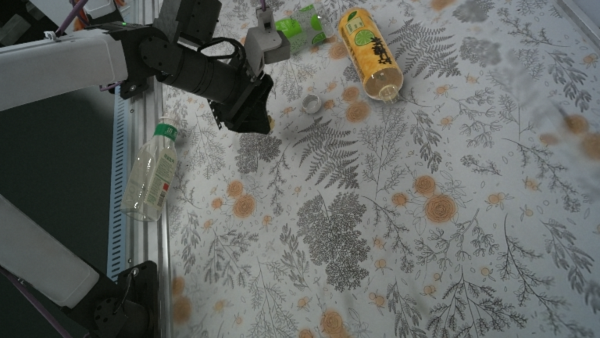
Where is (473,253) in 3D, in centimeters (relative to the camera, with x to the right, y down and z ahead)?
(21.6, 10.5, 56.1)

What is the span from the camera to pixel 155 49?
1.740 ft

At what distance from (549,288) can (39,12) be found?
5.491 feet

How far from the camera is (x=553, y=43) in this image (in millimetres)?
657

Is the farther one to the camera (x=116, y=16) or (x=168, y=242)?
(x=116, y=16)

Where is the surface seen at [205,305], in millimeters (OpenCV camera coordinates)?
(-142, 205, 677)

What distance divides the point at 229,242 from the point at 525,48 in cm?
53.9

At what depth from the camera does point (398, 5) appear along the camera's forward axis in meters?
0.82

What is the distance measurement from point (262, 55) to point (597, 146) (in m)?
0.44

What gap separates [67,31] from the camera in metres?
1.29

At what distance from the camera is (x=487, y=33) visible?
712 millimetres

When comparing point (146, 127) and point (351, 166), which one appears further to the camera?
point (146, 127)

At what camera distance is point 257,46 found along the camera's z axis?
0.61m

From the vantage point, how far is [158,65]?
1.767 feet

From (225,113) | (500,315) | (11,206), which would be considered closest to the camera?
(11,206)

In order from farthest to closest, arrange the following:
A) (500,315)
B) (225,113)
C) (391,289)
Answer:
(225,113), (391,289), (500,315)

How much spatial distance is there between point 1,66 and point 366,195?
1.527 ft

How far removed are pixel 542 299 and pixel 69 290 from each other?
55.2 cm

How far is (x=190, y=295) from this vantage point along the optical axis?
696 mm

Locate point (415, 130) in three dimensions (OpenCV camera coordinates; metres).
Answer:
(0.174, -0.058, 0.679)

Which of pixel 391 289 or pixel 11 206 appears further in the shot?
pixel 391 289

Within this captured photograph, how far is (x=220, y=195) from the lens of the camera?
30.28 inches

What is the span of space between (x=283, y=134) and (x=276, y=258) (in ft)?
0.73
